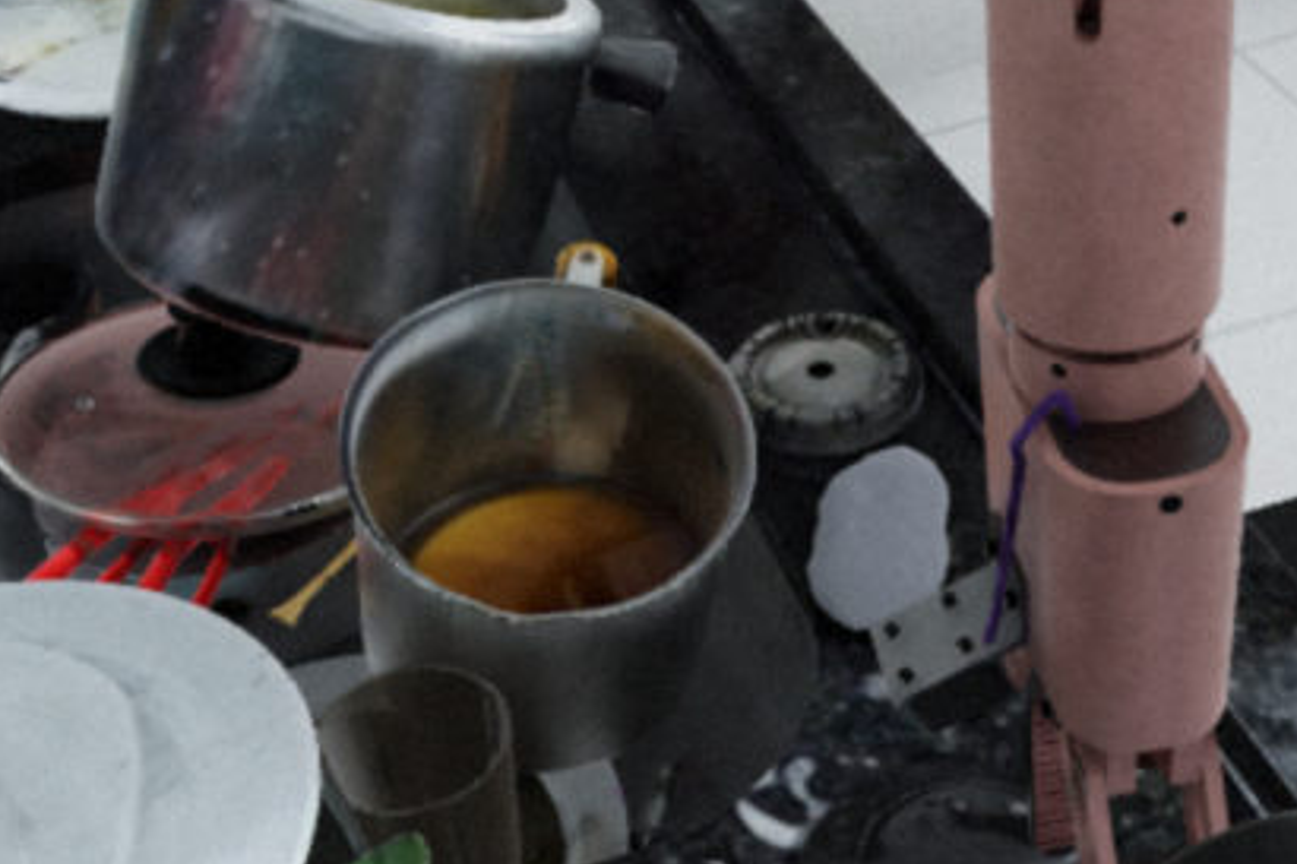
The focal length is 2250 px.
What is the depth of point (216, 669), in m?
0.679
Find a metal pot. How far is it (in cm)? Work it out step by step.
Pixel: (488, 454)
Edges: (523, 278), (591, 765)
Apparent size = √((591 - 523)² + (765 - 278)²) = 492 px
Actual size ≈ 18.7 cm
Depth = focal length × actual size / apparent size = 2250 × 18.7 / 492 = 85.5 cm
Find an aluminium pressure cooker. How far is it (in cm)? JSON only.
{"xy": [412, 162], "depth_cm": 91.5}
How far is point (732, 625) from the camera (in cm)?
90.7
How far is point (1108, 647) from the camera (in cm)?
49.2
